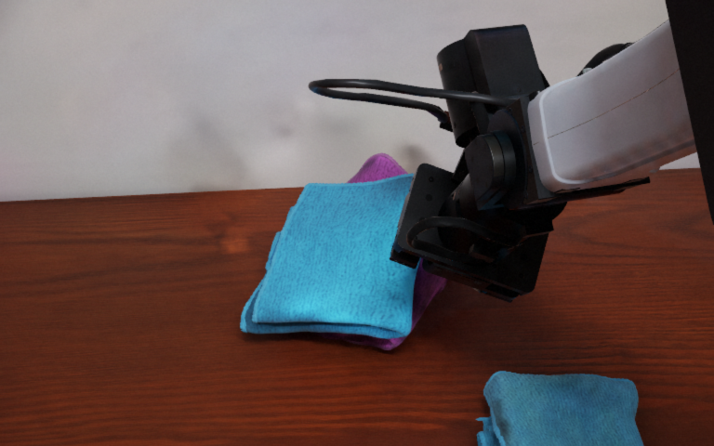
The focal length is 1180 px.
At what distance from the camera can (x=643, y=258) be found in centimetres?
106.6

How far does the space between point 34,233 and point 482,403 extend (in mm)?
450

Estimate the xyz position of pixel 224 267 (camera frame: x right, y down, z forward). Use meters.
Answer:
(-0.117, 0.039, 1.045)

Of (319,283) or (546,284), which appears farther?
(546,284)

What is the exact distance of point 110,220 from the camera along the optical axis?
1.104 meters

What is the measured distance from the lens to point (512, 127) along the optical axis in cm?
64.9

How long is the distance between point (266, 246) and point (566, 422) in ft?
1.137

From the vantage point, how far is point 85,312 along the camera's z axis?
98.7 centimetres

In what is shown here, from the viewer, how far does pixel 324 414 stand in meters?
0.888

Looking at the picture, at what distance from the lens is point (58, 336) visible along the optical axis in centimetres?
96.0

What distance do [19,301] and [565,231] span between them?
0.493 m

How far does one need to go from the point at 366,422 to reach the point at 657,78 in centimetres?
44.2

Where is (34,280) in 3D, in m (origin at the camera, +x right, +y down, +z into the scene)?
(-0.279, 0.050, 1.024)

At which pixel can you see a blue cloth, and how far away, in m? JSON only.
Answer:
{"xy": [312, 275], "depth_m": 0.939}

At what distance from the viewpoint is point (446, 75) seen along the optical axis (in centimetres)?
75.0

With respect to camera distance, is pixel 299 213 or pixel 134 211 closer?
pixel 299 213

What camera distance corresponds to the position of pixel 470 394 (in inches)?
35.81

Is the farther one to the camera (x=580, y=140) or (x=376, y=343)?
(x=376, y=343)
